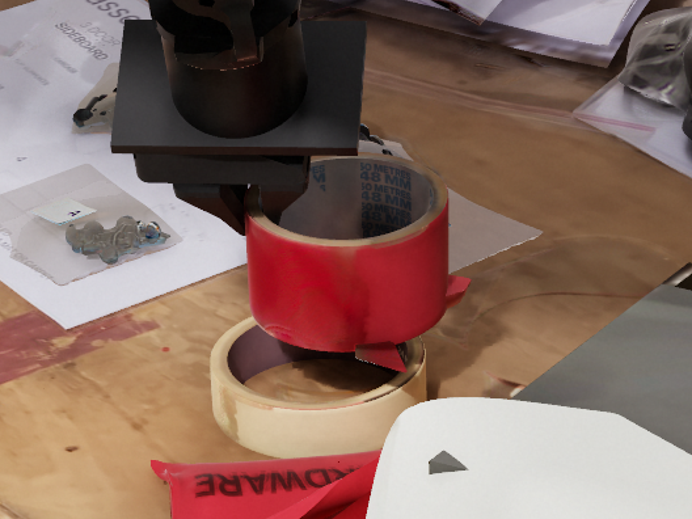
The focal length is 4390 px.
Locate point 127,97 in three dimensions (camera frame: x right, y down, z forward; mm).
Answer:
(-91, -67, 1821)

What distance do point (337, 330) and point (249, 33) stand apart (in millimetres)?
191

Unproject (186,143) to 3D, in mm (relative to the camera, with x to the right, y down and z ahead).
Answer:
(-65, -48, 1806)

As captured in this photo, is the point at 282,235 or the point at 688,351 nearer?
the point at 688,351

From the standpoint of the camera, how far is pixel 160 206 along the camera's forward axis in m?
2.094

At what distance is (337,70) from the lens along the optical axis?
1821 millimetres

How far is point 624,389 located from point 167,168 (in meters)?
0.226

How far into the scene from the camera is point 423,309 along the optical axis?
1.879m

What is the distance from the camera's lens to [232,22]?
1718 millimetres

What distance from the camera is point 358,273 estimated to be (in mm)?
1854

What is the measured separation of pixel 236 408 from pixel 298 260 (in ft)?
0.262

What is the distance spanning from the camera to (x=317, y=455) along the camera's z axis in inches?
74.36

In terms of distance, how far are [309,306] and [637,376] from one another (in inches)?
7.44

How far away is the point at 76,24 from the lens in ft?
7.447

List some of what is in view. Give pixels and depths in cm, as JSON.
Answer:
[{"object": "red tape roll", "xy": [391, 273], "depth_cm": 185.8}, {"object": "red hardware pouch", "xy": [247, 509], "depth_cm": 181.5}]

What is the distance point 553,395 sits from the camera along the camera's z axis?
1.720 m
